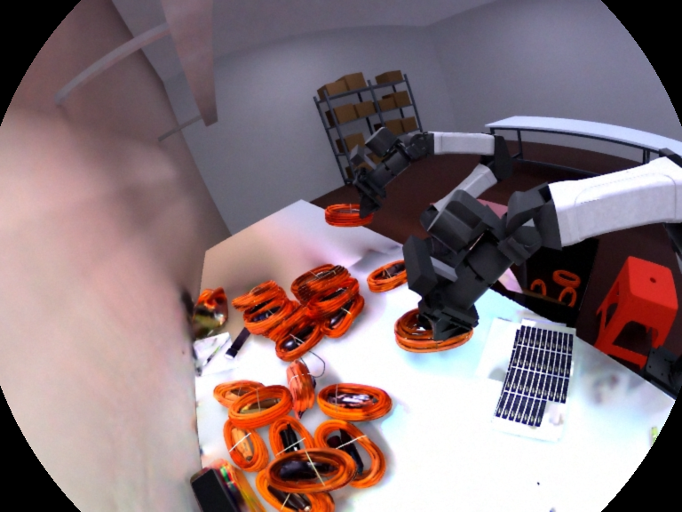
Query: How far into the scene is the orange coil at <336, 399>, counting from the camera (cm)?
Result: The depth is 41.7 cm.
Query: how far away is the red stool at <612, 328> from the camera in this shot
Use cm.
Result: I'd estimate 62.3 cm.
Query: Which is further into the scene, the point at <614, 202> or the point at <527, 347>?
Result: My answer is the point at <527, 347>.
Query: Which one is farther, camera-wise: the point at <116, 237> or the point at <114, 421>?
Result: The point at <116, 237> is the more distant one.
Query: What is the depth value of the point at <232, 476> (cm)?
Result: Maybe 29.4 cm.
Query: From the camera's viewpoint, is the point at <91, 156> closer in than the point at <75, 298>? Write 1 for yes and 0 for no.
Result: 0
